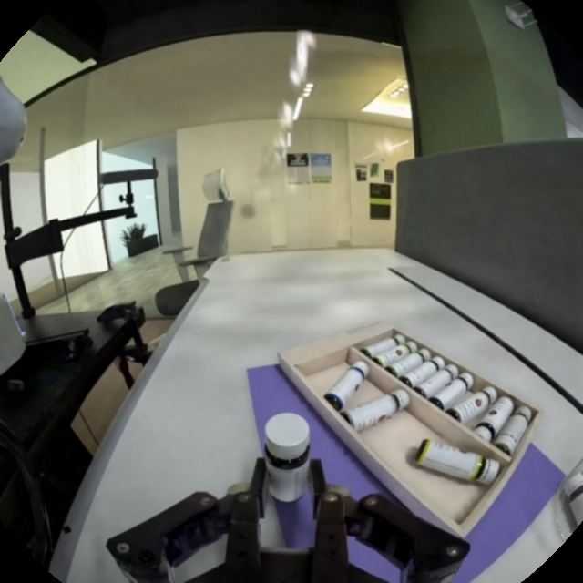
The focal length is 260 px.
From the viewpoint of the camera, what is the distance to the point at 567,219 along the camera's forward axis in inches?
10.98

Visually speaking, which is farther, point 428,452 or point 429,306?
point 429,306

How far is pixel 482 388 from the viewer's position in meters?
0.231

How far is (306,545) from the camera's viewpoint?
0.385ft

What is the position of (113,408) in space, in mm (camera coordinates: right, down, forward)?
(-978, 643, 1063)

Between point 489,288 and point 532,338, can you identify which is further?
point 489,288

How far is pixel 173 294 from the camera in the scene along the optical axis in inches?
58.28

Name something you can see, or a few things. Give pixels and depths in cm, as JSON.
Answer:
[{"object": "white bottle", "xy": [293, 484], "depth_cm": 11.5}, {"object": "chair", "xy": [209, 246], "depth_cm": 170.2}]

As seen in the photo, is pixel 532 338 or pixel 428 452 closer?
pixel 428 452

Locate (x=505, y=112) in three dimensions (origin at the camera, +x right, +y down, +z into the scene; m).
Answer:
(1.297, -1.087, 0.883)

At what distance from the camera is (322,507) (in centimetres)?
8.4

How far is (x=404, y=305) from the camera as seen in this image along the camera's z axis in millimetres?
509

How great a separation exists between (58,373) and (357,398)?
0.408m

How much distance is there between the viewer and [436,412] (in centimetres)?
20.2

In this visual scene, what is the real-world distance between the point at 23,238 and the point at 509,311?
1.130m

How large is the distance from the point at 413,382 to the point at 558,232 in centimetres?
47.1

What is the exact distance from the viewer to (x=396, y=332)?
0.359 m

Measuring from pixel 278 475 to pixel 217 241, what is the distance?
163.9 centimetres
